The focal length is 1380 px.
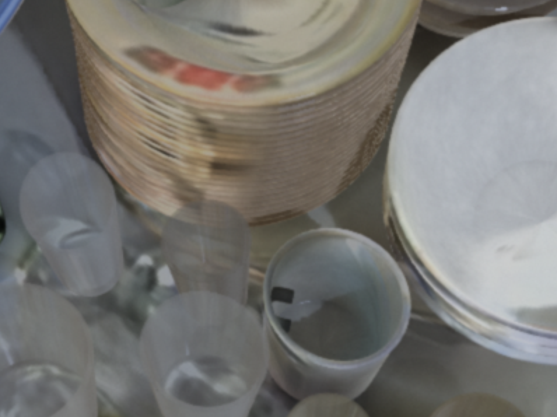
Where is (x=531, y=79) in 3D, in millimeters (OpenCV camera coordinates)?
(153, -78, 835)

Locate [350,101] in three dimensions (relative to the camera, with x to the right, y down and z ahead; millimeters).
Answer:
(38, -57, 733)

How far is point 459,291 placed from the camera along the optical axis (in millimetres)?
732

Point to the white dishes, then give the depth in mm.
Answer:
(533, 149), 848 mm

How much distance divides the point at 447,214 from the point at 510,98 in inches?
3.31

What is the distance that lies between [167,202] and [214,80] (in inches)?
5.52

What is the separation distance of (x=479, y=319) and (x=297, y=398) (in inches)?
5.23

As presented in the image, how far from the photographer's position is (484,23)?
858mm

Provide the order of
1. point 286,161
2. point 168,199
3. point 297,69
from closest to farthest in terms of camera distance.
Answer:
point 297,69 < point 286,161 < point 168,199

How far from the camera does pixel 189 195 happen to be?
80.6cm

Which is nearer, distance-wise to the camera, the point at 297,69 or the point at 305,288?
the point at 297,69

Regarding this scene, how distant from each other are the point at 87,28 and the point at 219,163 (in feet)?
0.345

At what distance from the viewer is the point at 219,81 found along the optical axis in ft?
2.317

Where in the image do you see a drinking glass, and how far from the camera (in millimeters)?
(220, 349), 814 millimeters

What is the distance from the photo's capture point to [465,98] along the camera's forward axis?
826 millimetres

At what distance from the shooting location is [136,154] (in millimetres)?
794

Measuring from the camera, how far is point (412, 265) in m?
0.767

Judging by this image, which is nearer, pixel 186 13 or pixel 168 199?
pixel 186 13

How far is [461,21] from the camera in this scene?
85.8 cm
